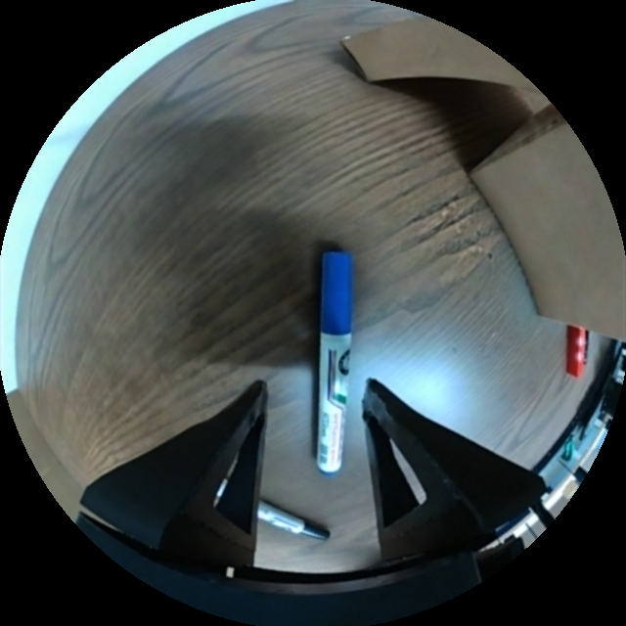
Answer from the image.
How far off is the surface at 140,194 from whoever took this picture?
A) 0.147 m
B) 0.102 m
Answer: B) 0.102 m
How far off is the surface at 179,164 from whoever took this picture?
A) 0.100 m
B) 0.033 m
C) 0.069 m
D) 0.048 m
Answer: A) 0.100 m
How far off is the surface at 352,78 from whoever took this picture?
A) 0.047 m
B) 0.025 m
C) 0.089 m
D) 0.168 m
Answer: C) 0.089 m
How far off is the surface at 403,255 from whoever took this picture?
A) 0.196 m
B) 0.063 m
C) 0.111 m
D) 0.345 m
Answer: C) 0.111 m
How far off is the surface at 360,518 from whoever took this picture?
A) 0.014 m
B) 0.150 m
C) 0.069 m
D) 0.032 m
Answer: B) 0.150 m
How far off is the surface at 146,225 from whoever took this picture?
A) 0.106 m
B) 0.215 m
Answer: A) 0.106 m
